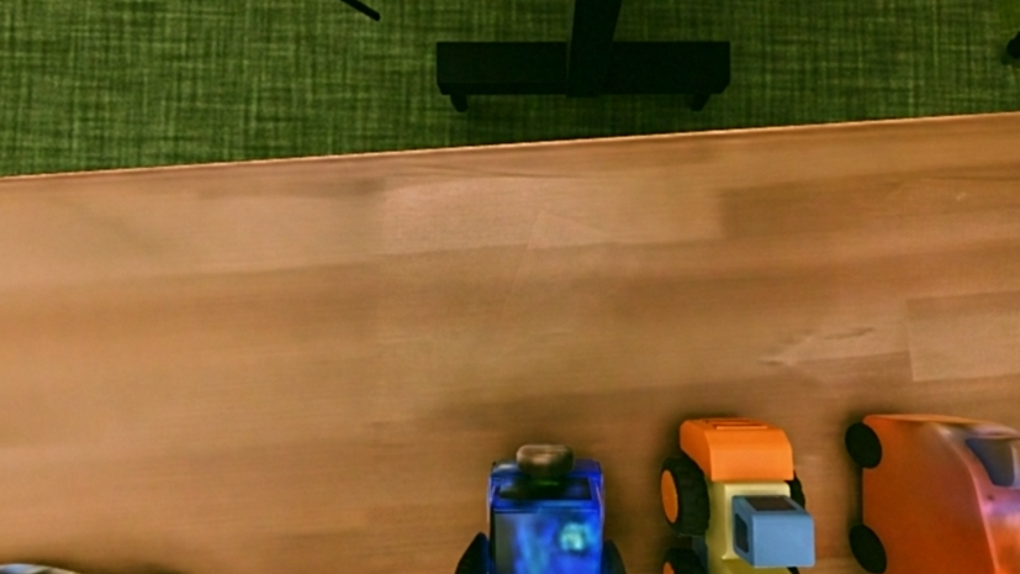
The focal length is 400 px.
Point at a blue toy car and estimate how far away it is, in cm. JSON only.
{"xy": [543, 572], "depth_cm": 14.1}
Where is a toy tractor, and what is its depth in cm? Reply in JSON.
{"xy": [734, 467], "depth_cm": 16.1}
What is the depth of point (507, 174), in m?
0.206
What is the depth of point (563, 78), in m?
0.565
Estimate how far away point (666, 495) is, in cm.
18.7
